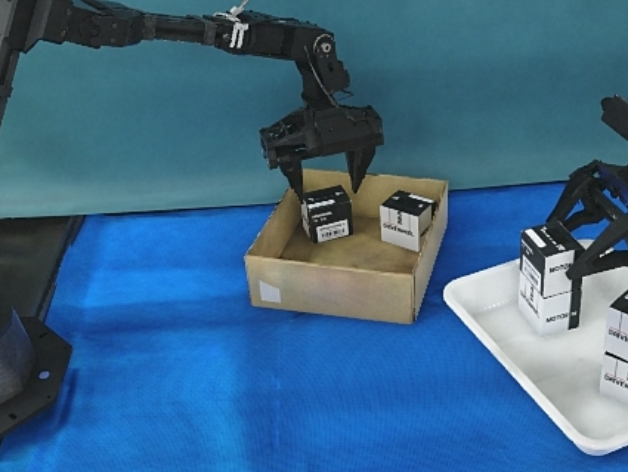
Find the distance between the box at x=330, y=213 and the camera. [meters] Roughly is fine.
about 1.2m
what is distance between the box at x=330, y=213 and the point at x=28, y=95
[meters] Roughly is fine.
about 0.4m
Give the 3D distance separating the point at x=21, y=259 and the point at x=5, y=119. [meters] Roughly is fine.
about 0.2m
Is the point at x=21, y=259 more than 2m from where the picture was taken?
no
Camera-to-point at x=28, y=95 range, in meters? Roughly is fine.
about 1.3m
